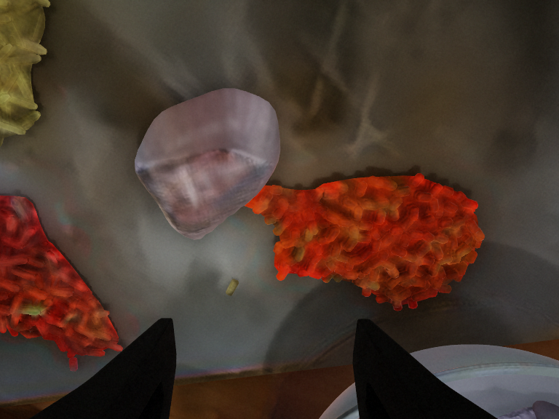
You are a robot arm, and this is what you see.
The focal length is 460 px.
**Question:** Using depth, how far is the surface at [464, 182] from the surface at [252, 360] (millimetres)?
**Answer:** 125 mm

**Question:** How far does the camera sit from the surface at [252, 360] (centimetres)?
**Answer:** 21.9 cm

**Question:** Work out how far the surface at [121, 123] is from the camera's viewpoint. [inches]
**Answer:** 6.6 in

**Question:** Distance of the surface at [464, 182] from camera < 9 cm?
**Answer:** no

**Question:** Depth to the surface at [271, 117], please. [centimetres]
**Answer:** 16.0 cm

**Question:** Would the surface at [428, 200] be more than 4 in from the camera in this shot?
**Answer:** yes

